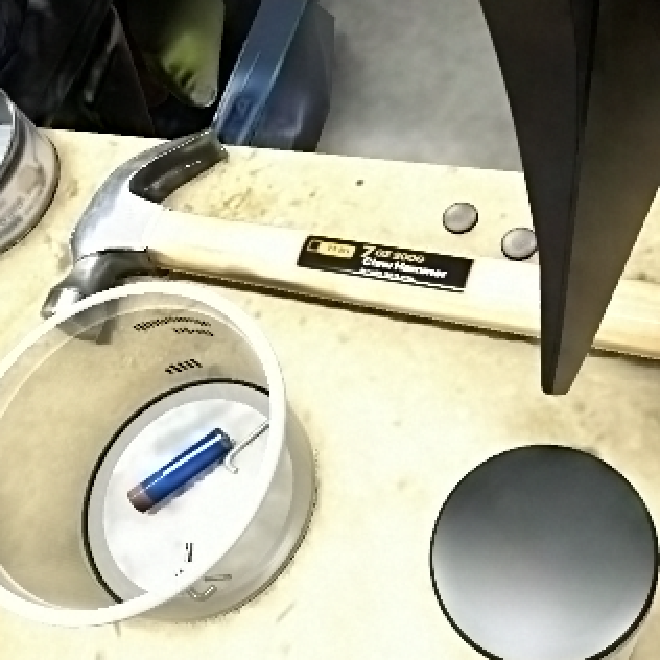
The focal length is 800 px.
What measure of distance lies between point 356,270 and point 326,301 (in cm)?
2.9

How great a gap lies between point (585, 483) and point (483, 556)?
2.8cm

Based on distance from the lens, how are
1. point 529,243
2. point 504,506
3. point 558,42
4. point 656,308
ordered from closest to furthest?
point 558,42 → point 504,506 → point 656,308 → point 529,243

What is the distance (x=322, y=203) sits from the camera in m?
0.37

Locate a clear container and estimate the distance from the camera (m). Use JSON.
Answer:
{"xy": [36, 464], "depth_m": 0.314}

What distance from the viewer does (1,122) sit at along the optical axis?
1.497 feet

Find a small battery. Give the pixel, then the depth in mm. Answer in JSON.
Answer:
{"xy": [197, 460], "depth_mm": 315}

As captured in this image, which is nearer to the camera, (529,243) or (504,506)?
(504,506)

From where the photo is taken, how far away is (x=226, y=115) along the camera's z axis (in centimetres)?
129.0

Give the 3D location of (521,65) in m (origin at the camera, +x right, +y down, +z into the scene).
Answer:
(0.031, -0.041, 0.129)

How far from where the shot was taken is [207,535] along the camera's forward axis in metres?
0.31

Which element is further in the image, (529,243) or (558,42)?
(529,243)

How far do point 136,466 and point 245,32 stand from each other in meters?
1.37

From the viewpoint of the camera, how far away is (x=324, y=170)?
37.7 cm

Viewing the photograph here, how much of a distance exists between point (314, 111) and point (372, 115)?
0.479 feet

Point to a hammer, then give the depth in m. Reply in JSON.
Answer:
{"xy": [105, 237], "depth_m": 0.370}

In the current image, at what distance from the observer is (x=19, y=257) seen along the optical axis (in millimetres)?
414

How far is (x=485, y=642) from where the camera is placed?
15.8 centimetres

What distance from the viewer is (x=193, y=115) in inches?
57.49

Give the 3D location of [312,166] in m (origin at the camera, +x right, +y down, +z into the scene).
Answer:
(-0.006, -0.073, 0.380)
